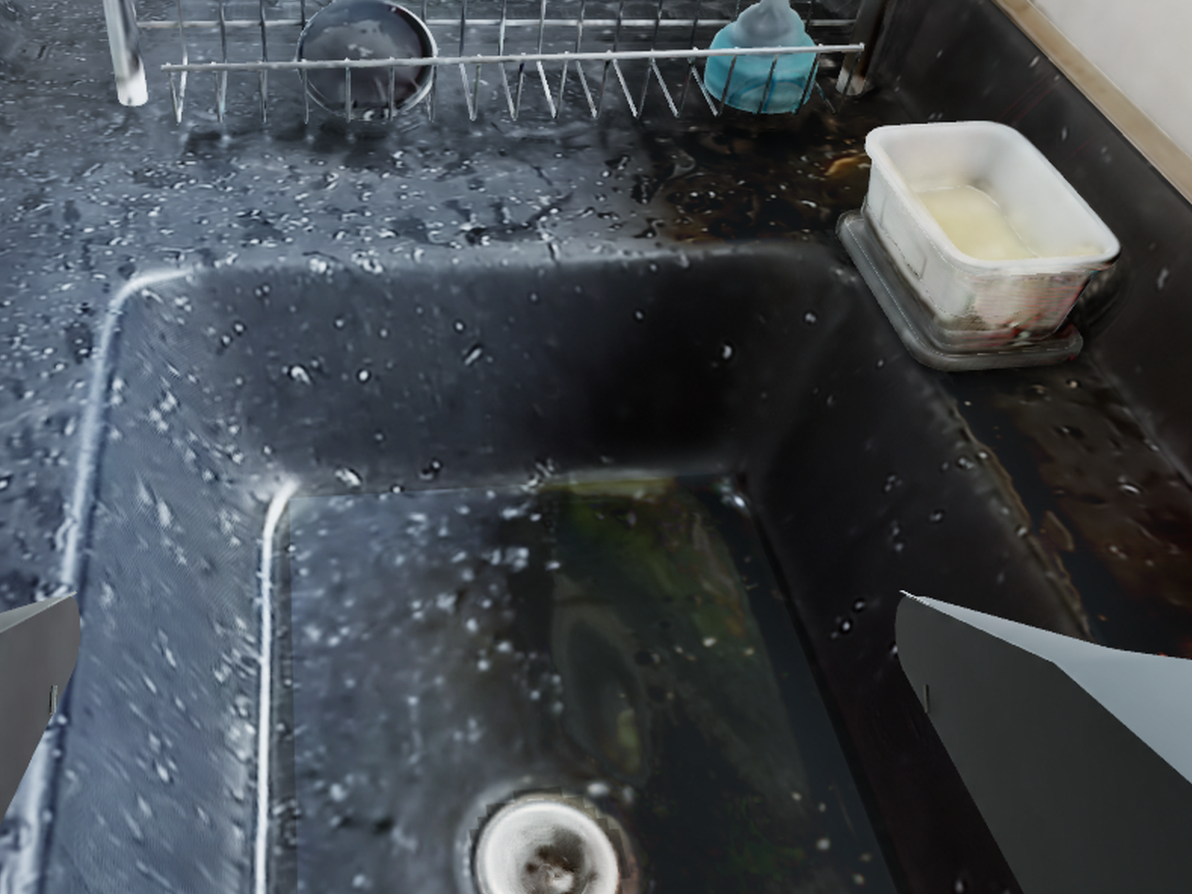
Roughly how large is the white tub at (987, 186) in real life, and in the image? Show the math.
Actual span ≈ 12.2 cm
Opposite edges: (882, 126), (1058, 325)
Span in the image = sqrt((1058 - 882)^2 + (325 - 126)^2) = 266 px
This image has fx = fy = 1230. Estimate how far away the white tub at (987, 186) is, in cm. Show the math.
Depth = focal length * actual span / span in the image = 1230 * 12.2 / 266 = 56.4 cm
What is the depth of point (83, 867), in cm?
36.8
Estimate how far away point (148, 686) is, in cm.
44.4
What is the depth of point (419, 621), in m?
0.558
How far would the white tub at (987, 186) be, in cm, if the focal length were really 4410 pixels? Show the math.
Depth = focal length * actual span / span in the image = 4410 * 12.2 / 266 = 202.3 cm
